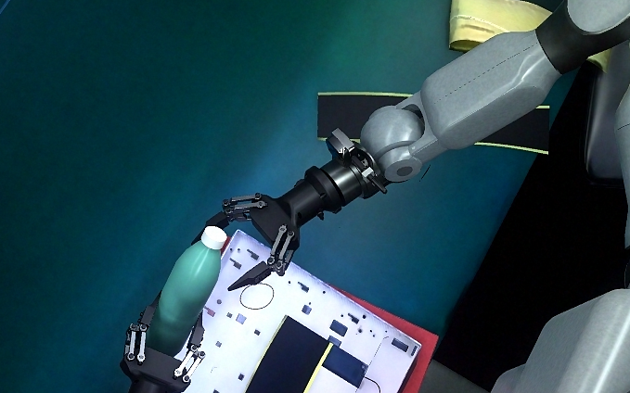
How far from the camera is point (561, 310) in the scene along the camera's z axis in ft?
9.533

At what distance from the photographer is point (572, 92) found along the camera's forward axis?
250.7 cm

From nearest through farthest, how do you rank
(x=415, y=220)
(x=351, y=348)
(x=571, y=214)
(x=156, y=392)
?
1. (x=156, y=392)
2. (x=351, y=348)
3. (x=415, y=220)
4. (x=571, y=214)

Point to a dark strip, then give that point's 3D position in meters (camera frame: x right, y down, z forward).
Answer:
[280,369], at (-0.051, 0.256, 1.864)

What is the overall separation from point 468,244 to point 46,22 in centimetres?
76.8

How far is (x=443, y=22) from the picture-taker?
2170mm

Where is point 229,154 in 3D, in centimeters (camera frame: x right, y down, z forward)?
(-13.7, -6.8, 201.8)

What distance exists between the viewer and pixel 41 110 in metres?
1.967

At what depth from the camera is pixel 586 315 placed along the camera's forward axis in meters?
1.457

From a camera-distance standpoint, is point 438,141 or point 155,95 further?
point 155,95

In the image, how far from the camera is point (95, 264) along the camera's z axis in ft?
6.303

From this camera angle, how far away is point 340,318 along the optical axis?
191.7 centimetres

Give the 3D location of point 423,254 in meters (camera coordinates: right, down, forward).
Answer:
(0.176, 0.094, 2.048)

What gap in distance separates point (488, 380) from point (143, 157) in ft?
3.822

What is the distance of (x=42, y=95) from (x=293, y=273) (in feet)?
1.590

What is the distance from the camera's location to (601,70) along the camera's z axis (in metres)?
2.272

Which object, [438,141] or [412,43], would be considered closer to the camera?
[438,141]

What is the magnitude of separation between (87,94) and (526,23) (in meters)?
0.752
